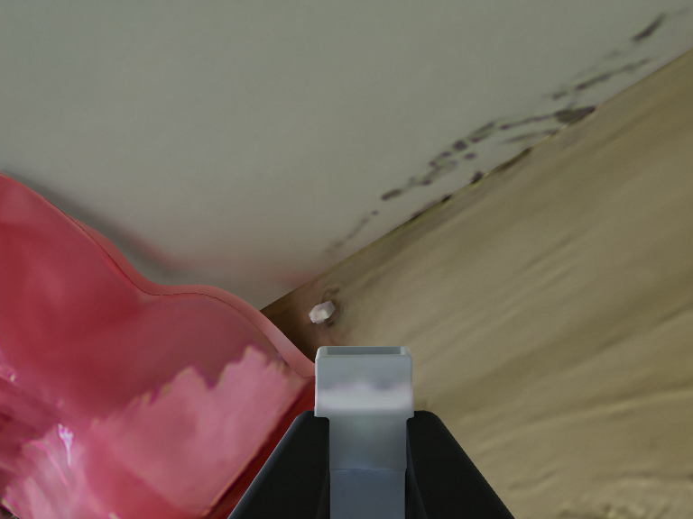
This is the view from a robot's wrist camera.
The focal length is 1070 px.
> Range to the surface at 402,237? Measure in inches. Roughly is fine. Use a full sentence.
The z-distance from the camera to the surface at 402,237 is 17 in.
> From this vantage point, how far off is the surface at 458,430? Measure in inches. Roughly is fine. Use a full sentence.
The distance between the lens and the surface at 458,430 is 14 in.
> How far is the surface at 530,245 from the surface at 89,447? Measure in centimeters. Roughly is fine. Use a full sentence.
Taking depth into account, the surface at 530,245 and the surface at 89,447 are 18 cm apart.
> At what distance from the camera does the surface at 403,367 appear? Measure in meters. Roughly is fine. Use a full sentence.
Seen from the camera, the surface at 403,367 lies at a depth of 0.11 m.
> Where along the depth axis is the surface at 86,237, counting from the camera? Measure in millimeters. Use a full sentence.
The z-distance from the camera to the surface at 86,237 is 413 mm.
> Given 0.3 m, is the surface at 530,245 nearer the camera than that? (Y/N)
N
